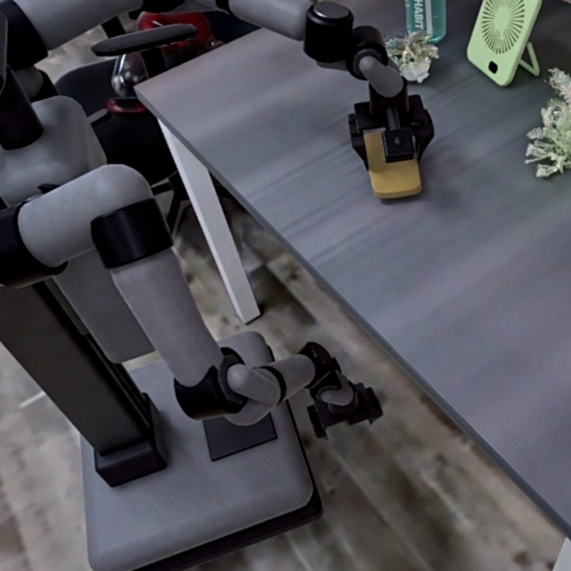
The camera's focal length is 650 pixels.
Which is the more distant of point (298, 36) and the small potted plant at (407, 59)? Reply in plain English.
Looks like the small potted plant at (407, 59).

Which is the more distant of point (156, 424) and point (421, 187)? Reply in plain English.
Looks like point (156, 424).

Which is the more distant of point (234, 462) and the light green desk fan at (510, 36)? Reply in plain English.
Looks like point (234, 462).

